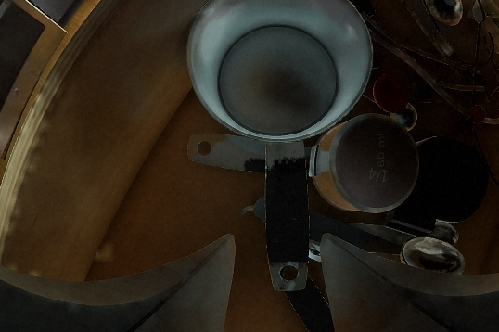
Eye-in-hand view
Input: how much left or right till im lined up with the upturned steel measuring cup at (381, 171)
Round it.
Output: right: 0.05 meters
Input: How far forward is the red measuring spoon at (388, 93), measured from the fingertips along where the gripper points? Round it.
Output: about 0.07 meters
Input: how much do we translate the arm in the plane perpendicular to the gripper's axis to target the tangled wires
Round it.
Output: right: 0.13 meters / up: 0.04 meters
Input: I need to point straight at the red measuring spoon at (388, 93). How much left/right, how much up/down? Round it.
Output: right: 0.07 meters / up: 0.04 meters
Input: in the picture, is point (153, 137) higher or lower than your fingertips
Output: higher
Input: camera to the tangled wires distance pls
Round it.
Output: about 0.13 meters
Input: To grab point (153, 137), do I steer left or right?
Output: left
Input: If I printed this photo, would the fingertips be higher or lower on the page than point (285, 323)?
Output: higher
